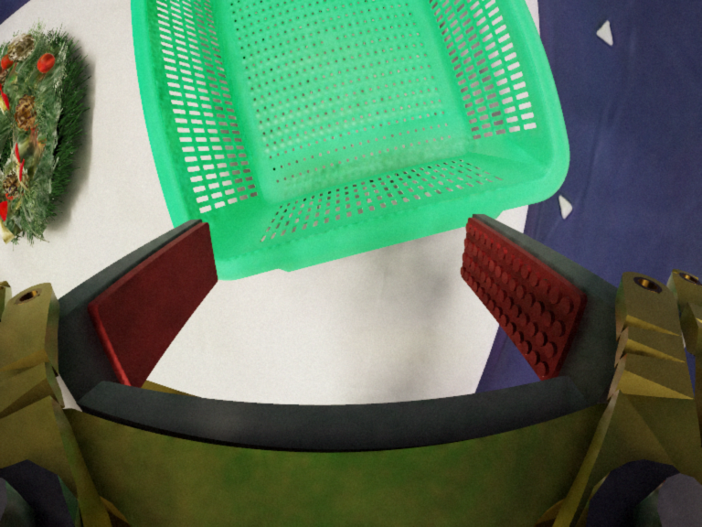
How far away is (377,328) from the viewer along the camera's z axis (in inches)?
12.38

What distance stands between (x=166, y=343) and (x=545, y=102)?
22.4cm

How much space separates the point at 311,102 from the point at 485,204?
0.176 m

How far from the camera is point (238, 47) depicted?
0.736 feet

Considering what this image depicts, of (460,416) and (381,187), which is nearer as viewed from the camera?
(460,416)

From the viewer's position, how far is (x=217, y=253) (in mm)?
185

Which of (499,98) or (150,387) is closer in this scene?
(499,98)

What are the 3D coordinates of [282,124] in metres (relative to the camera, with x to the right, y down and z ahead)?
(-0.061, -0.124, 0.249)

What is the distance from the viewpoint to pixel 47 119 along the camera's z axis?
0.587ft

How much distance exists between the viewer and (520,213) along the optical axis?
274mm

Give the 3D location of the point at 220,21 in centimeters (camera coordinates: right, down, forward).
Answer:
(-12.8, -23.9, 21.3)

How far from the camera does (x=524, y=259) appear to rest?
6.2 centimetres

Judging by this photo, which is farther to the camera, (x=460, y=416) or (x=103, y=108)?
(x=103, y=108)

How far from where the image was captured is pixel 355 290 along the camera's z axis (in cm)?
30.2

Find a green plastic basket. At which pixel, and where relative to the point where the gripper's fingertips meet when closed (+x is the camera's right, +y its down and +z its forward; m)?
[547,145], offset (0.134, -0.068, 0.051)

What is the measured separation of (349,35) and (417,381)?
1.233ft

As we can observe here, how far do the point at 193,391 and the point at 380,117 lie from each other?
0.402 meters

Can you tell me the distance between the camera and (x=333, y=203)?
0.219 m
